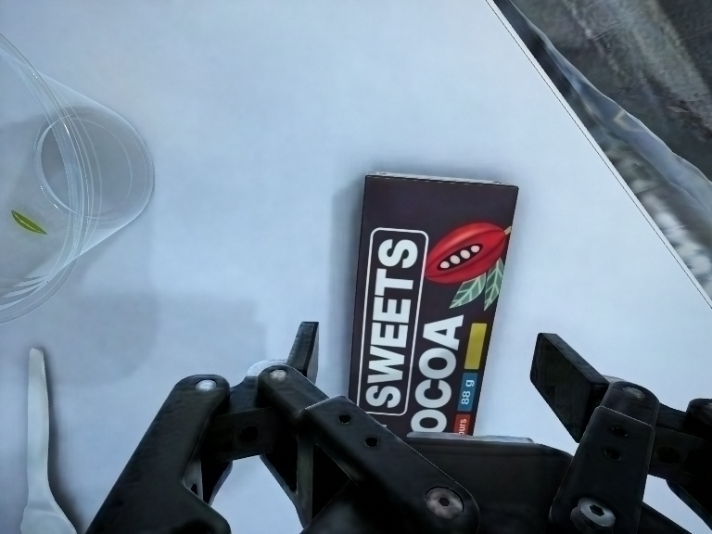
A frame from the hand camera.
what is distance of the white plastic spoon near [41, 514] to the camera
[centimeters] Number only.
23.3
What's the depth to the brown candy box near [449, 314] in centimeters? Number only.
17.5
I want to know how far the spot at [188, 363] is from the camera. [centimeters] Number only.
21.0
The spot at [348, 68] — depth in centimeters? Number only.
16.8
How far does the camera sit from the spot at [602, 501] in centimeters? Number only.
6.9
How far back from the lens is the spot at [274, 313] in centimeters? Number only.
20.0
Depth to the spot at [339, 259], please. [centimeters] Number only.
19.2
